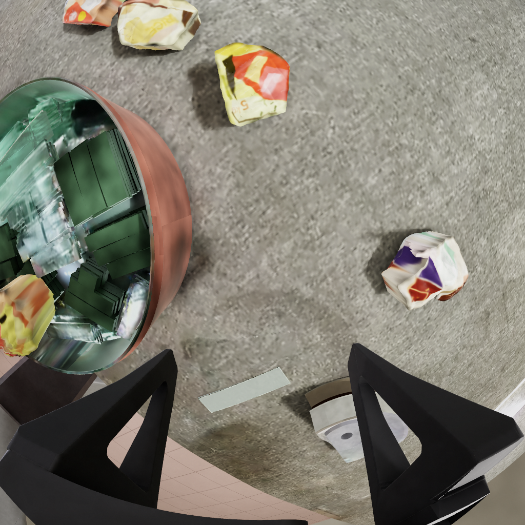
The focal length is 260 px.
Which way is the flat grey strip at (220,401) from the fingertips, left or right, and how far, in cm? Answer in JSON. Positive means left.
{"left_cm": 4.3}
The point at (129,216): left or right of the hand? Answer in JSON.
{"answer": "left"}
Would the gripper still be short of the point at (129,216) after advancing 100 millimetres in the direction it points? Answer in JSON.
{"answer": false}
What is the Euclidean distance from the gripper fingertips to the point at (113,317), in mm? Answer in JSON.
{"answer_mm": 130}
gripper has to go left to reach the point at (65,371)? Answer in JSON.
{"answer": true}
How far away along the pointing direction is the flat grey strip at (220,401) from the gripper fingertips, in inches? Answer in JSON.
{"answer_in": 3.4}
